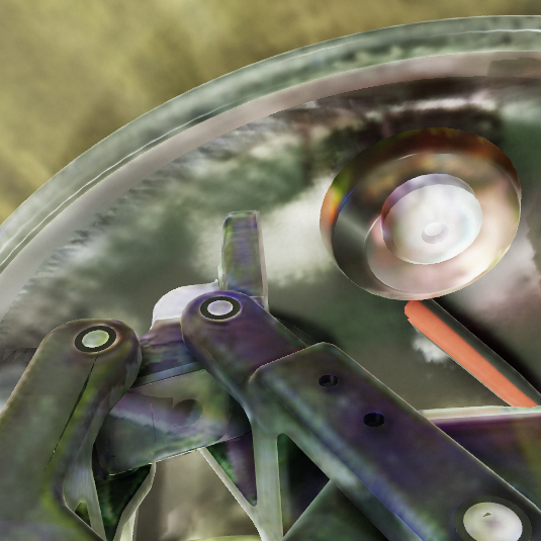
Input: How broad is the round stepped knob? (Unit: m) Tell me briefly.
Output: Close to 0.05 m.
